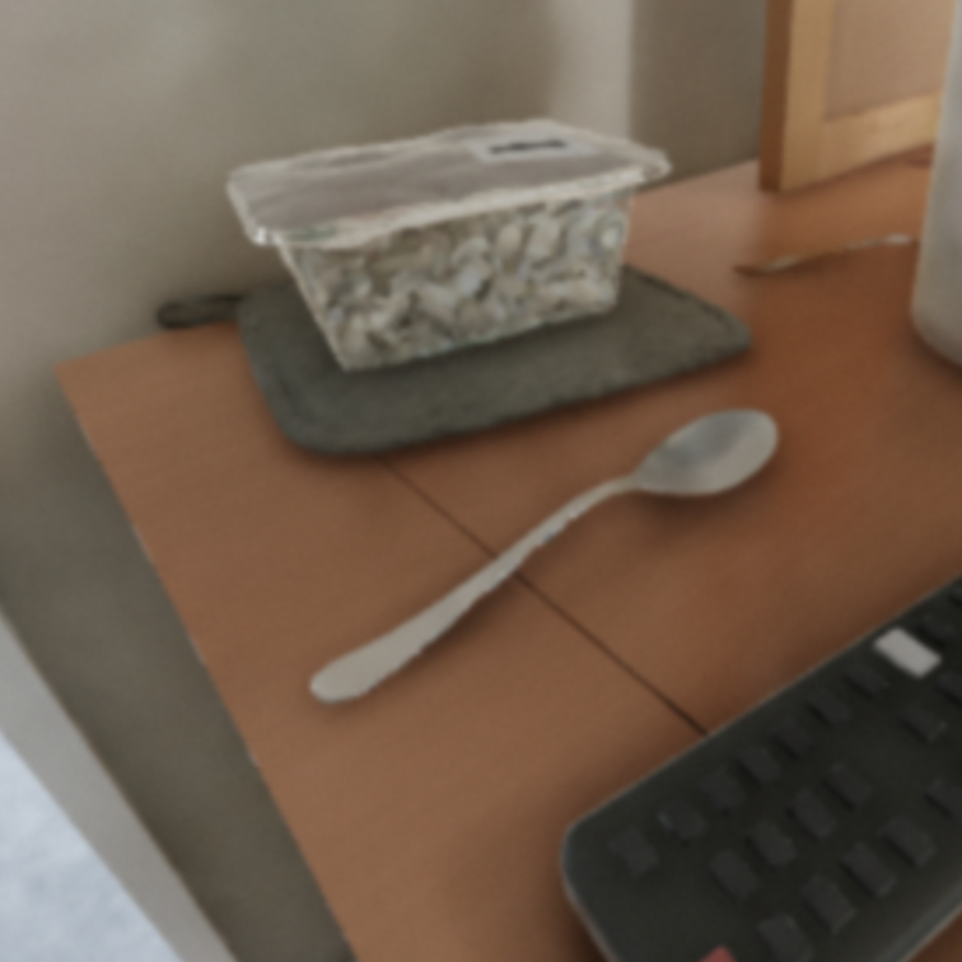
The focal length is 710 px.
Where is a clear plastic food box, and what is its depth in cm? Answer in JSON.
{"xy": [568, 222], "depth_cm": 30.7}
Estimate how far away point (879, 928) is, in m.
0.110
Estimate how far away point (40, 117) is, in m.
0.340
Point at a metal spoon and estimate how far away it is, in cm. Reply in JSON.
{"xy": [701, 474], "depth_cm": 24.4}
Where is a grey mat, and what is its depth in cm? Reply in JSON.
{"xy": [673, 337], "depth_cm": 31.7}
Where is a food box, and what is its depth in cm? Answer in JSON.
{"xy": [460, 169], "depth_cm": 29.0}
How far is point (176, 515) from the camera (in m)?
0.248
